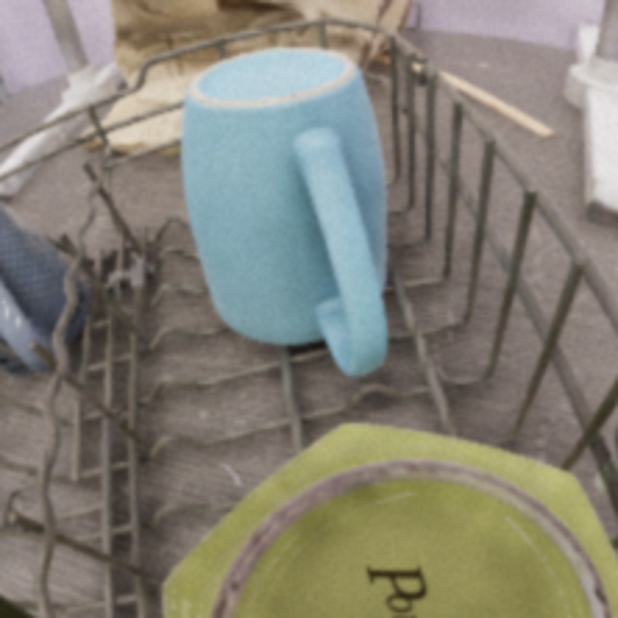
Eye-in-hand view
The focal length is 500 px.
Input: How far are pixel (488, 455) and the light blue cup at (285, 157) from each other?
Output: 0.122 metres
Input: Depth reading at the light blue cup at (285, 157)?
Output: 0.155 metres
Input: Could you estimate how far pixel (293, 201) is from the camera?
Output: 0.165 metres
Input: ok so pixel (379, 377) and pixel (45, 516), which one is further away from the camera in this shot
Output: Pixel (379, 377)
Input: Which sits closer to the camera, pixel (488, 455) or pixel (265, 224), in this frame?
Output: Pixel (488, 455)
Input: Range to pixel (418, 421)?
Output: 0.191 metres
